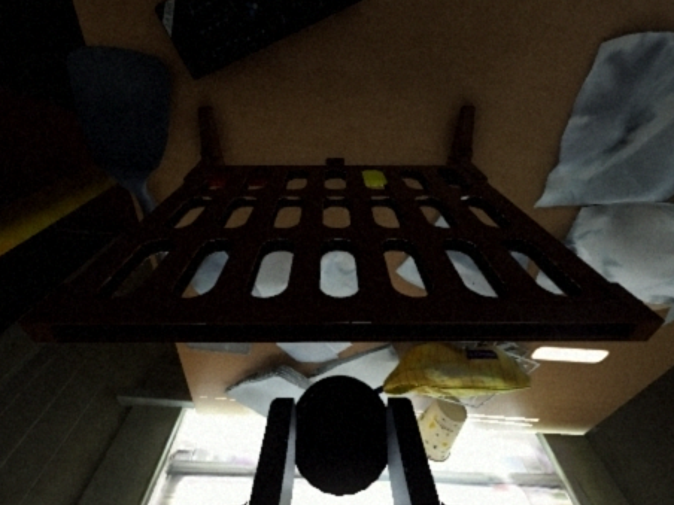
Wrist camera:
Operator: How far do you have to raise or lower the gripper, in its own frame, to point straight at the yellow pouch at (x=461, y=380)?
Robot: 0.255 meters down
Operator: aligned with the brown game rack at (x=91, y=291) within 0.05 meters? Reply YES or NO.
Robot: NO
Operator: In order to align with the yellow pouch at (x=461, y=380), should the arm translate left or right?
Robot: Right
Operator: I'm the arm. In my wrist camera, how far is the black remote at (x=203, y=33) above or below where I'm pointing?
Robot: 0.147 meters up
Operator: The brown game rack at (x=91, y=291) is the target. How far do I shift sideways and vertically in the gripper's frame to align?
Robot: 0.112 meters left and 0.015 meters up
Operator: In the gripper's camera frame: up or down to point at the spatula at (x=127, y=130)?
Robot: Up
